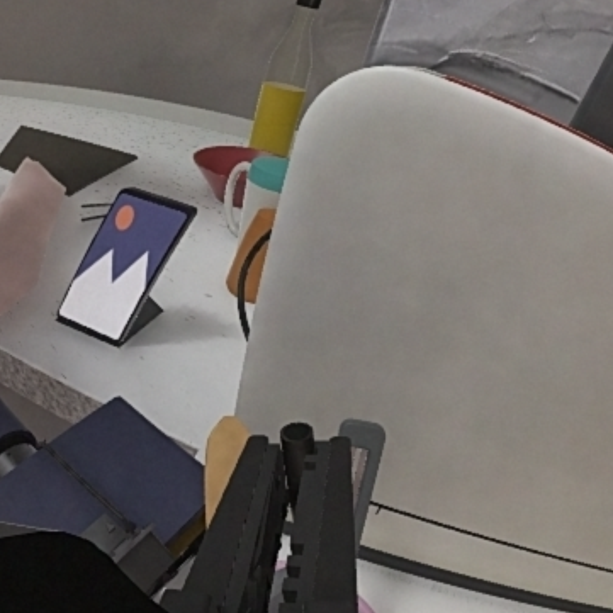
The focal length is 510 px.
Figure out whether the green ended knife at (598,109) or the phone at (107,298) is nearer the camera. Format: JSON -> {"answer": "green ended knife"}
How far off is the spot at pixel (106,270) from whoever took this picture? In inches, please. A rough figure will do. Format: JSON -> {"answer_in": 15}
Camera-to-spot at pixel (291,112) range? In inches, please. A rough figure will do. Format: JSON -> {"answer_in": 33}
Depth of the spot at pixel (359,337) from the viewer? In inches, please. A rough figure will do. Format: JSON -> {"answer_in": 8}
